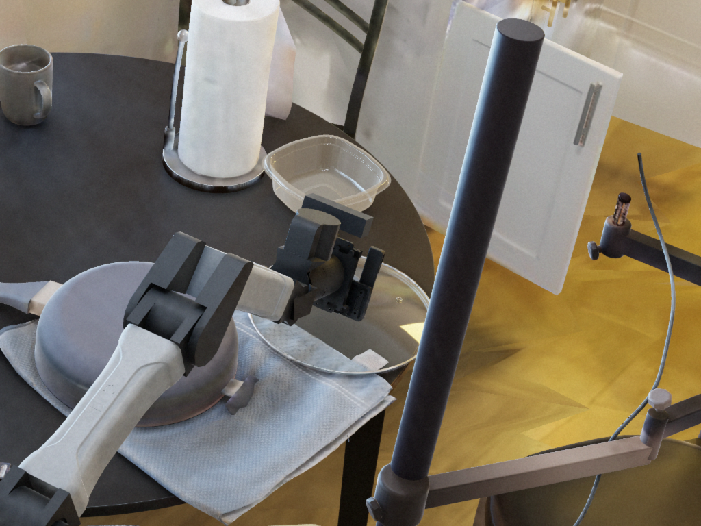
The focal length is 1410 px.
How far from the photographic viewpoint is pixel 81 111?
2.331m

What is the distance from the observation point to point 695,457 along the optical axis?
2244 millimetres

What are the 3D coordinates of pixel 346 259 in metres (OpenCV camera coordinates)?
(-0.005, -0.004, 1.851)

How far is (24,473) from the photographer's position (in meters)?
1.352

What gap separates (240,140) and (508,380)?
3.668 feet

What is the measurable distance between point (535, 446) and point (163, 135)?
1082mm

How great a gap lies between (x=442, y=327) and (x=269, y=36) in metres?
1.177

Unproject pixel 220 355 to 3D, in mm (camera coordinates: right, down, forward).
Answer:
(-165, 118, 1796)

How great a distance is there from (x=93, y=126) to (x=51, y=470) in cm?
104.3

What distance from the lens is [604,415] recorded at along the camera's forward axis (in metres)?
3.003

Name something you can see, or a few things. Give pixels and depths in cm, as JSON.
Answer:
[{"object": "white paper towel roll", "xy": [215, 121], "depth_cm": 213.0}, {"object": "paper towel holder", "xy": [210, 184], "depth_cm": 218.2}, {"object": "grey mug", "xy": [24, 74], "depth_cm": 220.5}, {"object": "chair", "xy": [372, 35], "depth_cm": 285.8}]

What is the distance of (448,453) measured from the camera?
2.853m

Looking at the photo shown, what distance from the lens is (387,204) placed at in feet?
7.297

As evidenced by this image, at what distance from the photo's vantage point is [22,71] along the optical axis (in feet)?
7.523

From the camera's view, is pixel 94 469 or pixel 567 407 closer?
pixel 94 469

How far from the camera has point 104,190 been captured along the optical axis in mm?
2163

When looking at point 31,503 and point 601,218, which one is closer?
point 31,503

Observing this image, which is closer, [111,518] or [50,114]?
[50,114]
